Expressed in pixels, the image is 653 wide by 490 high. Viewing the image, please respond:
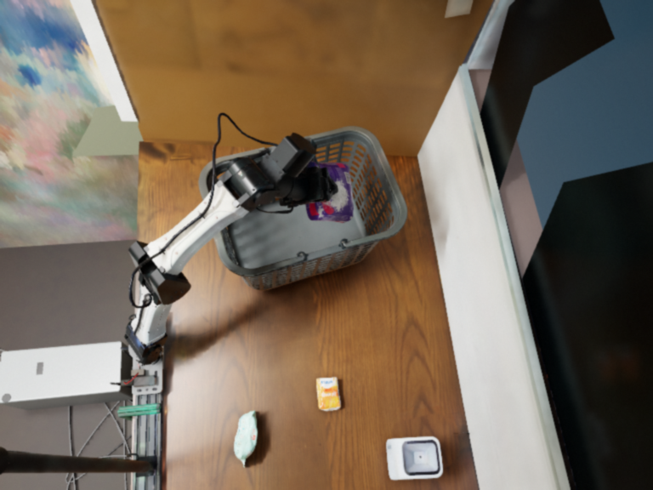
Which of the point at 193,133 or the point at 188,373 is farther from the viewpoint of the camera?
the point at 193,133

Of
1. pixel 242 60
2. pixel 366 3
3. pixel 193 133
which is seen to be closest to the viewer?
pixel 366 3

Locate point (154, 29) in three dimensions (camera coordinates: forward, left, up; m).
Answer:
(1.159, 0.376, 0.471)

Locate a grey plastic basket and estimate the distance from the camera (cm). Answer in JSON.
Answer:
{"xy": [266, 259], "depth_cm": 141.0}

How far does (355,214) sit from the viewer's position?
1.48m

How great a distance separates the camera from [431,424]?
131.4 cm

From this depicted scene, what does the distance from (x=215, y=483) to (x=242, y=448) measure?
116 millimetres

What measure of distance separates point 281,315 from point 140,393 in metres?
0.39

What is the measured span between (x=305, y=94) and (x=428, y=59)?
0.32m

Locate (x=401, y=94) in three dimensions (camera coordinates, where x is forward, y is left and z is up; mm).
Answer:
(1351, -191, 384)

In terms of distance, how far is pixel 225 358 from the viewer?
52.37 inches

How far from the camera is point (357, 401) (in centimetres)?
131.9

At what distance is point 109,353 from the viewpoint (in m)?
1.79

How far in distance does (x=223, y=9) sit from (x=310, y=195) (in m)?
0.44

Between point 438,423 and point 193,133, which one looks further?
point 193,133

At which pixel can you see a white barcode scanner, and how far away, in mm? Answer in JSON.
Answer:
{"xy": [427, 449], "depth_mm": 1239}

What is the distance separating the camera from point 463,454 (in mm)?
1294

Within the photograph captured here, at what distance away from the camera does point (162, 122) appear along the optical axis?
1462 mm

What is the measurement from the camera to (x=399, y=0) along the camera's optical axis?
1.09 metres
